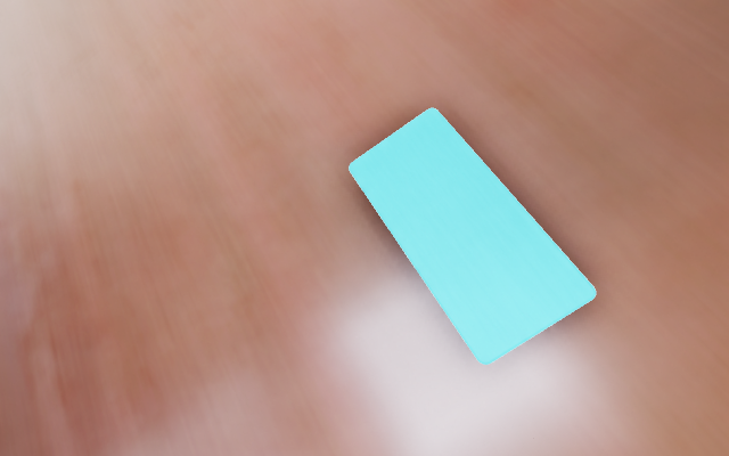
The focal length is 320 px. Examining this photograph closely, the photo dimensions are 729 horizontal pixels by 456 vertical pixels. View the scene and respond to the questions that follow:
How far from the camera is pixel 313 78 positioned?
11.7 cm

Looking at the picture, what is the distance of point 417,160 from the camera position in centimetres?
8.3

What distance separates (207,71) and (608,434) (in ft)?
0.560

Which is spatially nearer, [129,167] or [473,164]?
[473,164]

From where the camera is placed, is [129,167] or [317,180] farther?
[129,167]

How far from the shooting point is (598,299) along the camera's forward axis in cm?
7.8

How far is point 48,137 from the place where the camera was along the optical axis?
146 mm

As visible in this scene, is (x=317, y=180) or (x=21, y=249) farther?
(x=21, y=249)

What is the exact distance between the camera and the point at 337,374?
3.49 inches

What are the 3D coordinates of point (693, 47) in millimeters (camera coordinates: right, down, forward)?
(89, -49, 87)

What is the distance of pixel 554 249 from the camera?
0.230 feet

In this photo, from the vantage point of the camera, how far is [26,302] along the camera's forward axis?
123 mm

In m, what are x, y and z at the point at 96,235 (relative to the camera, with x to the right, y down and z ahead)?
(-0.102, 0.003, 0.123)

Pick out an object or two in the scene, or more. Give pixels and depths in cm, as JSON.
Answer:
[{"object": "turquoise block", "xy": [409, 176], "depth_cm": 8.3}]

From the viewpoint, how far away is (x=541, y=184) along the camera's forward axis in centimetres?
8.8

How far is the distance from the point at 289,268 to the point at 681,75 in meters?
0.121
